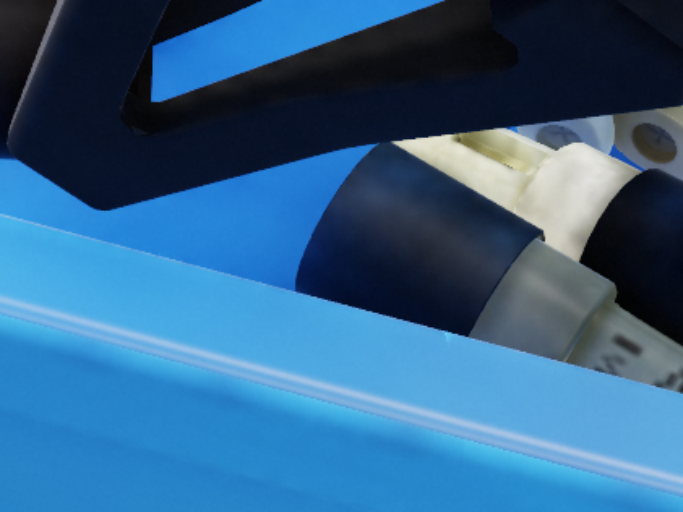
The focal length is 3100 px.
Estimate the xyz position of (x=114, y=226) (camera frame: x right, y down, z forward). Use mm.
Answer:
(-29, -4, 396)

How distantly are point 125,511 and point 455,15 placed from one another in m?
0.065

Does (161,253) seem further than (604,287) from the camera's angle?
Yes

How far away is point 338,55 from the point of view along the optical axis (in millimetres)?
334

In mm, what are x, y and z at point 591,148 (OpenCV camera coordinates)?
(31, -14, 390)

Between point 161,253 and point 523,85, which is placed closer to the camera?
point 523,85

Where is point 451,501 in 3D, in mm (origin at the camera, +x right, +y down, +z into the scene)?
(10, 22, 276)

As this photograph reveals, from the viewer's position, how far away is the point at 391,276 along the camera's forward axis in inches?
14.48

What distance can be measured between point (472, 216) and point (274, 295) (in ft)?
0.299

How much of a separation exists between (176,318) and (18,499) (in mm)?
40

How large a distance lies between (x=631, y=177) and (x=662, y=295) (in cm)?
1.8

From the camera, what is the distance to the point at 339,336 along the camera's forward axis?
0.914 ft

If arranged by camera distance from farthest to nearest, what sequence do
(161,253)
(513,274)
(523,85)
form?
(161,253) > (513,274) > (523,85)

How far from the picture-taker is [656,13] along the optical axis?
0.302m

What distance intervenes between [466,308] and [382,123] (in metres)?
0.041

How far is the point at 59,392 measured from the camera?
0.280 meters

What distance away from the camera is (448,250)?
367 mm

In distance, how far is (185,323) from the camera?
0.278 metres

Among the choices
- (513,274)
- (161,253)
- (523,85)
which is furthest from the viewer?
(161,253)

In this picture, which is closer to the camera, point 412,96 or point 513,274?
point 412,96

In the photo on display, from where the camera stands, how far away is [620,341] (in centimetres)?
36.7

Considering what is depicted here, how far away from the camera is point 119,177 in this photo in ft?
1.138
